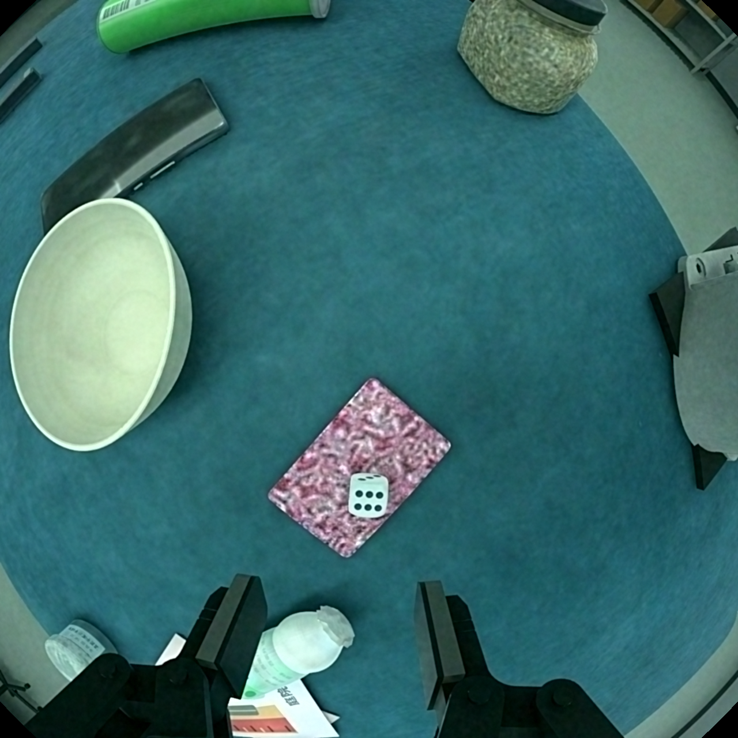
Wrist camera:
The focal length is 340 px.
Question: In the actual world, the jar at <557, 47> is how far from pixel <614, 115>?
Answer: approx. 164 cm

Question: What's the depth of the pink card at <380, 428> in this frame?
Answer: approx. 17 cm

Question: please estimate depth for the jar at <557, 47>
Answer: approx. 12 cm

Question: please estimate depth for the black smartphone at <155, 138>
Answer: approx. 16 cm

Question: For this image, is the camera closer to pixel <100, 187> or not, when compared with pixel <614, 115>?
Answer: yes

Question: Find the real distance, not the image one, between the pink card at <380, 428> and the black smartphone at <155, 138>.
Answer: approx. 24 cm

Question: Distance of the white die at <364, 497> from camera < 7 cm?
Answer: no

Question: camera to pixel <722, 262> distance pls
Answer: approx. 17 cm

